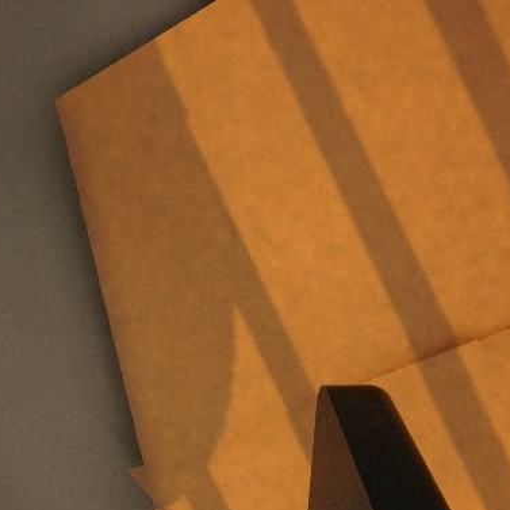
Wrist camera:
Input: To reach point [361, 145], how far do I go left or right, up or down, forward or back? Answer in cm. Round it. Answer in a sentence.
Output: The arm brings its fingertips to point [361, 145] by translating the gripper 4 cm to the right, 2 cm up and 7 cm forward.
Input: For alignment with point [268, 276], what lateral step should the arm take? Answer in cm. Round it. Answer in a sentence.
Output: Seen from the wrist camera, point [268, 276] is offset from the fingertips by 2 cm to the right.
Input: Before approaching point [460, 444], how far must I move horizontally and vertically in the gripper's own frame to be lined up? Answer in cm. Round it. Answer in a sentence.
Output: The alignment correction needed for point [460, 444] in the end effector's frame is 6 cm to the right and 3 cm down.
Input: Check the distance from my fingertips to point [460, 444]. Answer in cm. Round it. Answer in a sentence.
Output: Point [460, 444] sits 8 cm from the gripper's fingertips.
